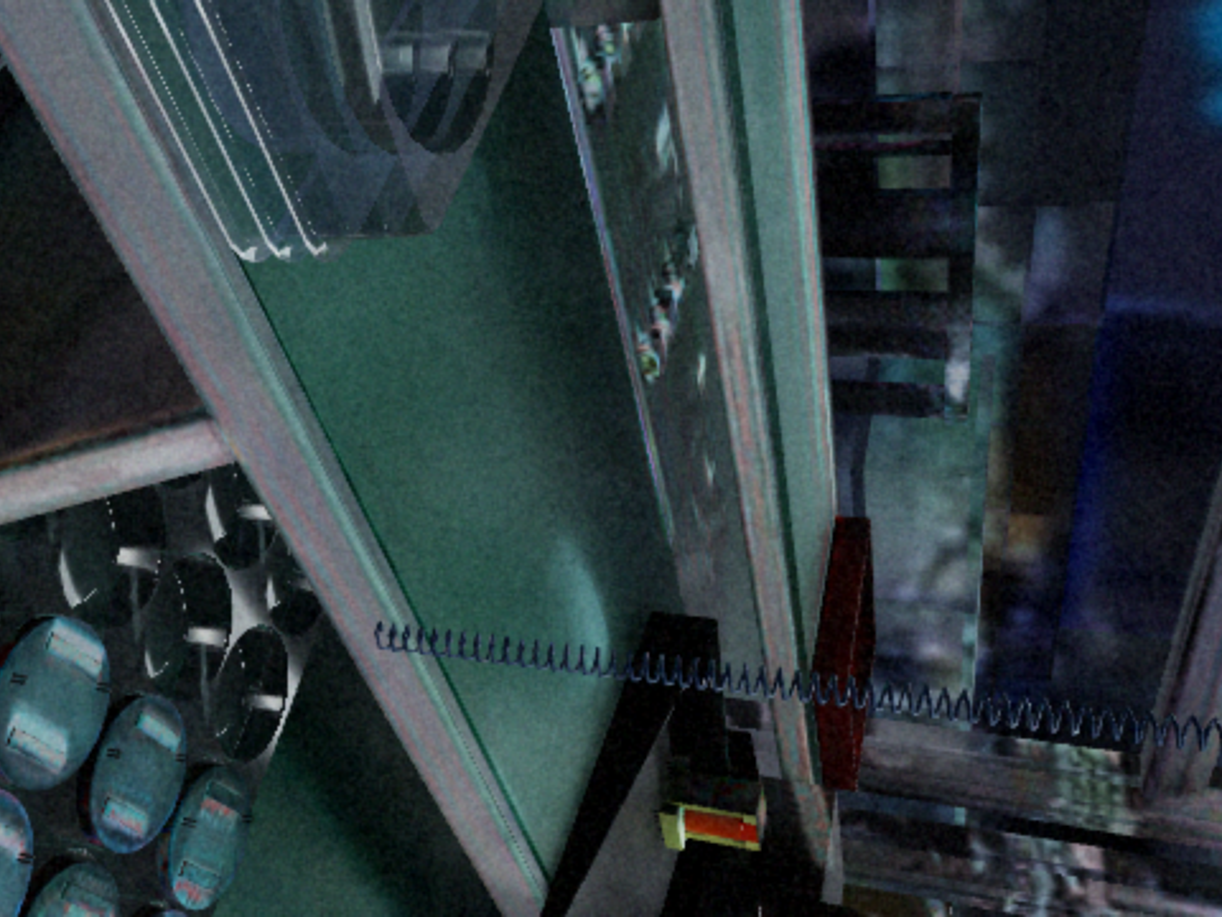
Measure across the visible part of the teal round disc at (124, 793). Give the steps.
Physical size: about 6.0 cm
Endpoints: (107, 847), (157, 695)
Size in pixels = sqrt((157 - 107)^2 + (847 - 695)^2) = 160 px
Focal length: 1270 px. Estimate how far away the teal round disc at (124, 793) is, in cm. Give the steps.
Depth = focal length * physical size / size in pixels = 1270 * 6.0 / 160 = 47.6 cm
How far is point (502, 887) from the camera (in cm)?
50.7
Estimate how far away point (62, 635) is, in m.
0.453
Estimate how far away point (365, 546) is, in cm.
33.9
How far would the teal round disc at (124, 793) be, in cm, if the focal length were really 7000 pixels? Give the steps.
Depth = focal length * physical size / size in pixels = 7000 * 6.0 / 160 = 262.5 cm
